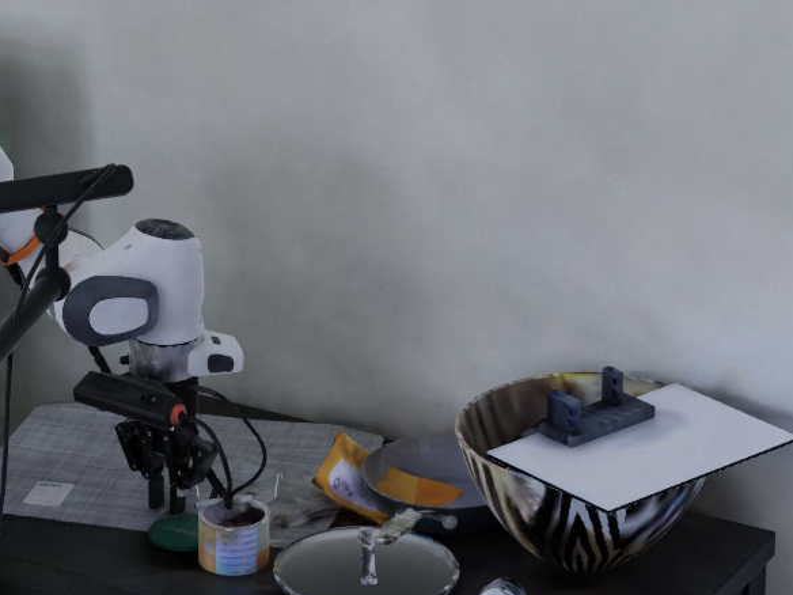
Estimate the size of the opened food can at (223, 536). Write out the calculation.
Actual size ≈ 8.0 cm
Edge pixels: (198, 538), (268, 533)
Size in pixels = √((268 − 198)² + (538 − 533)²) = 70 px
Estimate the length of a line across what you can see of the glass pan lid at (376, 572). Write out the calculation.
Actual size ≈ 20.9 cm
Edge pixels: (274, 572), (458, 572)
Size in pixels = 458 − 274 = 184 px
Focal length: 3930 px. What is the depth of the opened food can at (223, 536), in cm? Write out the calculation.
Depth = focal length × actual size ÷ size in pixels = 3930 × 8.0 ÷ 70 = 449.1 cm
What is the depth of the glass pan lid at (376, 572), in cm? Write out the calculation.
Depth = focal length × actual size ÷ size in pixels = 3930 × 20.9 ÷ 184 = 446.4 cm
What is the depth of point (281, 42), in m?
4.715
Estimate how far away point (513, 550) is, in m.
4.566
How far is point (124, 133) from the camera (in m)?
4.874
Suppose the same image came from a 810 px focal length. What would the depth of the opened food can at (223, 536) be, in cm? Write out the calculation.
Depth = focal length × actual size ÷ size in pixels = 810 × 8.0 ÷ 70 = 92.6 cm
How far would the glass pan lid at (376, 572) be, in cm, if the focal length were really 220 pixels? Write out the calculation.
Depth = focal length × actual size ÷ size in pixels = 220 × 20.9 ÷ 184 = 25.0 cm
